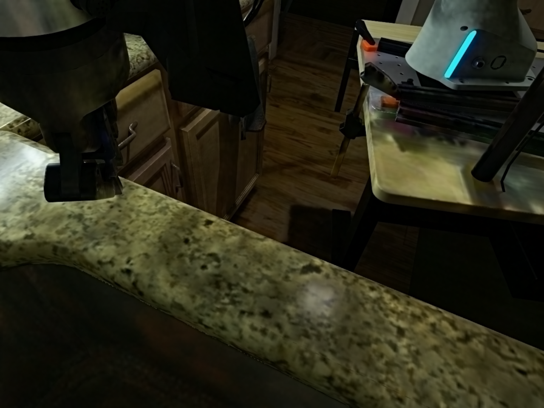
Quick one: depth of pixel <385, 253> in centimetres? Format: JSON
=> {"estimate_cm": 142}
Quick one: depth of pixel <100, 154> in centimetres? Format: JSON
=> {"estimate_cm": 23}
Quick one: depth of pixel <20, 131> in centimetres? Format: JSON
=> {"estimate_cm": 40}
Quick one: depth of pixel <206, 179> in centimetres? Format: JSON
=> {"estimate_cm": 102}
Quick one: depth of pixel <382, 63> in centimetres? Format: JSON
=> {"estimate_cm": 67}
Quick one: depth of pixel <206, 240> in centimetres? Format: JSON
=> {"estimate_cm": 30}
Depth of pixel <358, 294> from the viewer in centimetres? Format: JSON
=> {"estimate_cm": 28}
